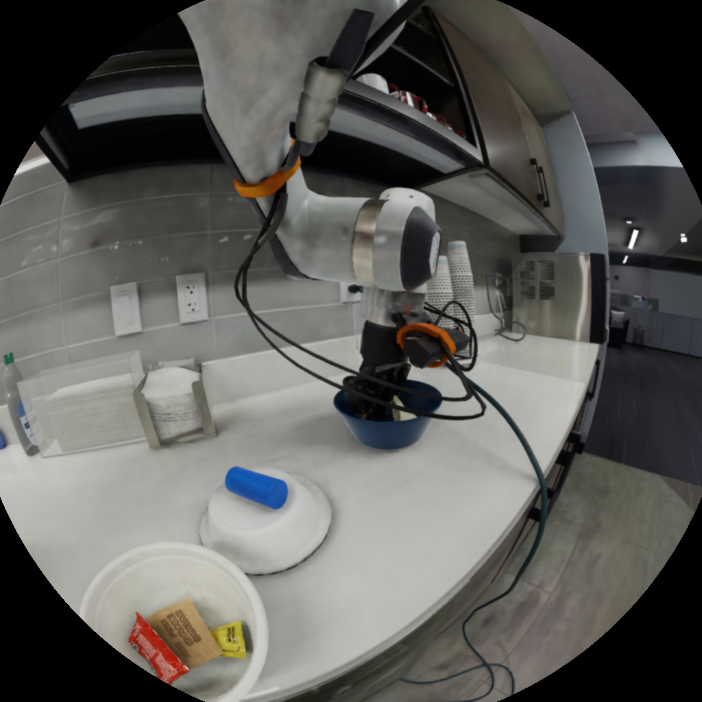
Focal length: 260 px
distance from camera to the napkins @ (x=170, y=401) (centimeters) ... 38.6
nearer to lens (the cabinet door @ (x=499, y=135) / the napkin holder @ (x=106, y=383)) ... napkin holder
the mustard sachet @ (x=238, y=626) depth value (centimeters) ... 10.2
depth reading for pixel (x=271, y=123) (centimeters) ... 11.1
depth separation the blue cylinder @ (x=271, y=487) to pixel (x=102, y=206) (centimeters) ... 13.7
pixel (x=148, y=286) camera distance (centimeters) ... 45.5
